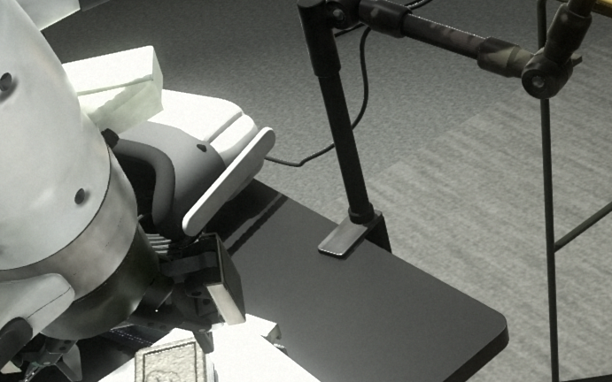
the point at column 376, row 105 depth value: 106 inches
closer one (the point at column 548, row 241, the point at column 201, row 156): the point at column 201, row 156
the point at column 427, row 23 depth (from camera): 35 inches
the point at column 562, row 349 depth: 76 inches
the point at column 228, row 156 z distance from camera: 42 inches
